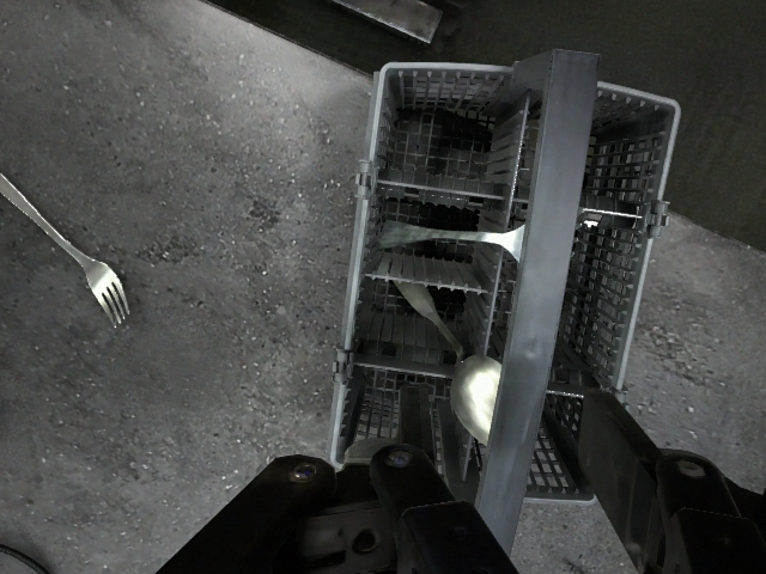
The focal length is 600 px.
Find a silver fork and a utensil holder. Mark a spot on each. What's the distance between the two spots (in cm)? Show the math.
Silver fork: pixel (95, 269), depth ≈ 44.1 cm
Utensil holder: pixel (541, 291), depth ≈ 21.2 cm
Gap in the image plane ≈ 26.7 cm
Depth gap = 44.1 − 21.2 = 22.9 cm
Straight-line distance = √(gap in the image plane² + depth gap²) = √(26.7² + 22.9²) = 35.2 cm
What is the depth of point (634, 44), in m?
1.29
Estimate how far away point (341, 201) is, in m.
0.43
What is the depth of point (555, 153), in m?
0.21
